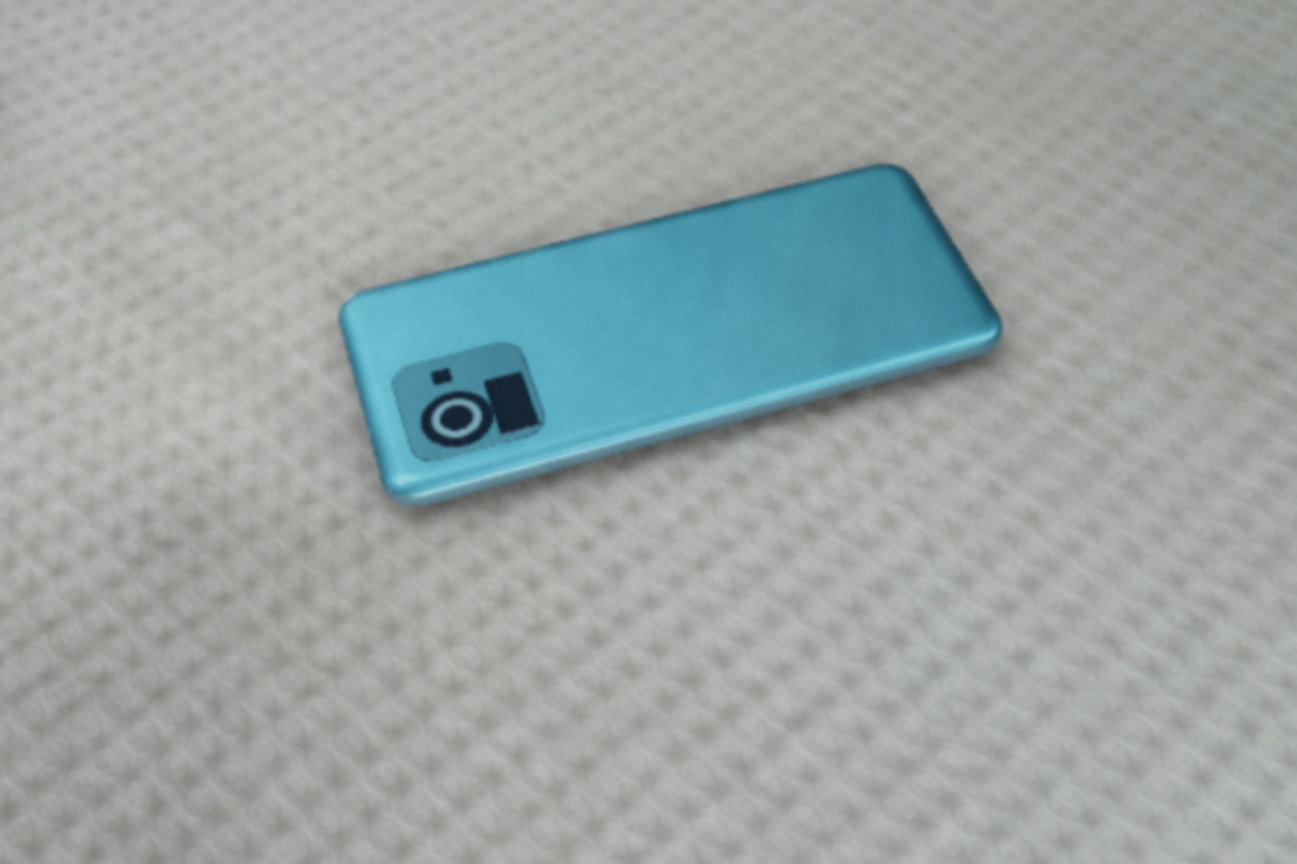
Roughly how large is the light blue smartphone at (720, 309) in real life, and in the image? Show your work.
Actual size ≈ 16.1 cm
Opposite edges: (361, 406), (956, 247)
Apparent size = √((956 − 361)² + (406 − 247)²) = 616 px
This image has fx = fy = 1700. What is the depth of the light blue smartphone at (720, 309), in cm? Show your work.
Distance = focal length × actual size ÷ apparent size = 1700 × 16.1 ÷ 616 = 44.4 cm
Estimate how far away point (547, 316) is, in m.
0.44
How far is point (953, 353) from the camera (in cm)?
43.1
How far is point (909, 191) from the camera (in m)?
0.47
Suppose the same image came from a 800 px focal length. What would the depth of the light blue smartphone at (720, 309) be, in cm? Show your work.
Distance = focal length × actual size ÷ apparent size = 800 × 16.1 ÷ 616 = 20.9 cm
